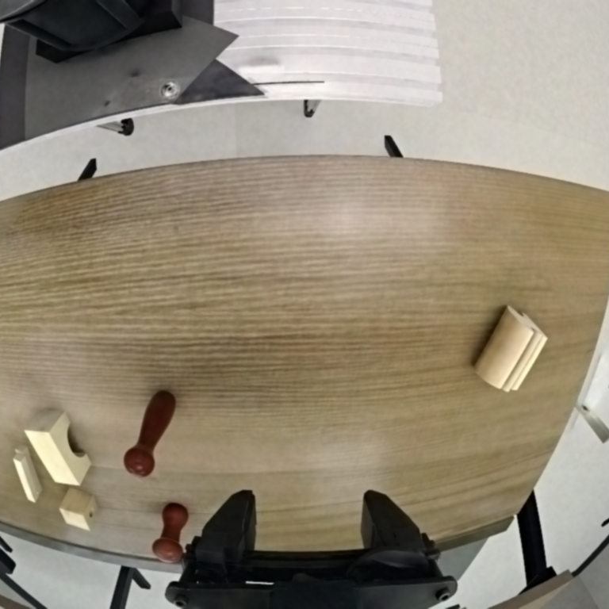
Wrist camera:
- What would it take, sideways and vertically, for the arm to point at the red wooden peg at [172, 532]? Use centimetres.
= left by 11.4, down by 9.4
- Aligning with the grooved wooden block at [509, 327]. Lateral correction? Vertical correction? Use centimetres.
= right by 13.9, up by 8.6
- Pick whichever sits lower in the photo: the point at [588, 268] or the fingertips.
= the fingertips
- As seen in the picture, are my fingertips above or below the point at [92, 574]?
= above
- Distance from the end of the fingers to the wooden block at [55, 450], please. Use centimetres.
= 20.5
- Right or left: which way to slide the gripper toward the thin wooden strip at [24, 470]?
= left
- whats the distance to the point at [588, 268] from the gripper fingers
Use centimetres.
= 28.2
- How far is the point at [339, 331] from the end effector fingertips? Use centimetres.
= 11.0
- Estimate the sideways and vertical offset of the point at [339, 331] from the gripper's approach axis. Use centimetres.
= right by 2.1, up by 8.5
